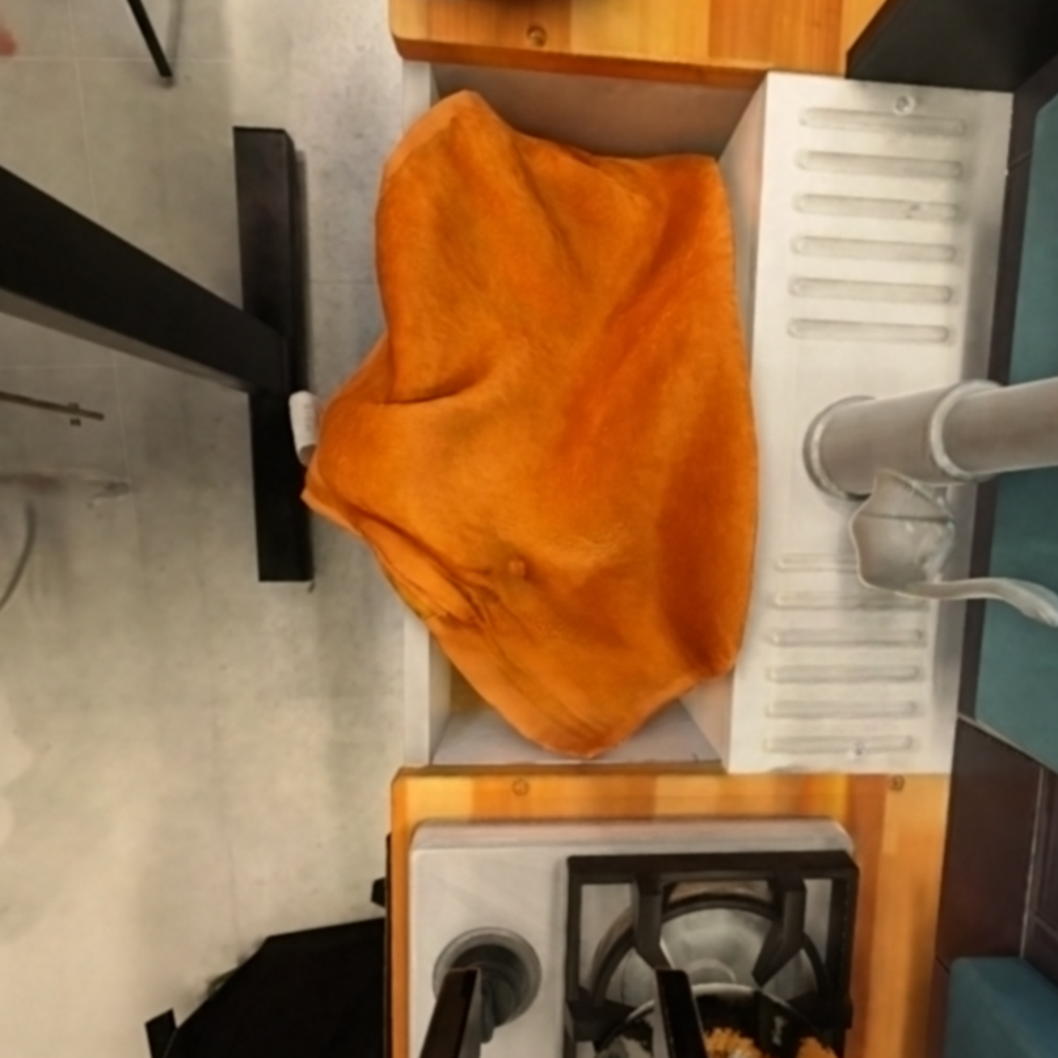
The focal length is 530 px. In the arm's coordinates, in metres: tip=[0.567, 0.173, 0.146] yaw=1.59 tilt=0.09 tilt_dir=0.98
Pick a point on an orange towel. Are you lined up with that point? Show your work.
Orange towel: pixel (570, 552)
Going straight down, the gripper lands at: (552, 687)
Gap right in the image ≈ 0.009 m
Gap up in the image ≈ 0.081 m
Image right, in the arm's axes = (cos(yaw), sin(yaw)) = (cos(1.59), sin(1.59)) = (-0.019, 1.000)
Image up, in the arm's axes = (-sin(yaw), cos(yaw)) = (-1.000, -0.019)
Move = gap right × image right + gap up × image up = 0.009 × (-0.019, 1.000) + 0.081 × (-1.000, -0.019) = (-0.081, 0.007) m
Target = tip + move = (0.567, 0.173) + (-0.081, 0.007) = (0.486, 0.180) m
Length of the move = √((-0.081)² + 0.007²) = 0.081 m
Lined up (within 0.02 m)? 0.081 ≥ 0.02, so no
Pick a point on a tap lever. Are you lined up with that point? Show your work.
Tap lever: pixel (1029, 594)
Going straight down, the gripper lands at: (552, 687)
Gap right in the image ≈ 0.138 m
Gap up in the image ≈ 0.079 m
Image right, in the arm's axes = (cos(yaw), sin(yaw)) = (cos(1.59), sin(1.59)) = (-0.019, 1.000)
Image up, in the arm's axes = (-sin(yaw), cos(yaw)) = (-1.000, -0.019)
Move = gap right × image right + gap up × image up = 0.138 × (-0.019, 1.000) + 0.079 × (-1.000, -0.019) = (-0.082, 0.136) m
Target = tip + move = (0.567, 0.173) + (-0.082, 0.136) = (0.485, 0.309) m
Length of the move = √((-0.082)² + 0.136²) = 0.159 m
Lined up (within 0.02 m)? 0.159 ≥ 0.02, so no
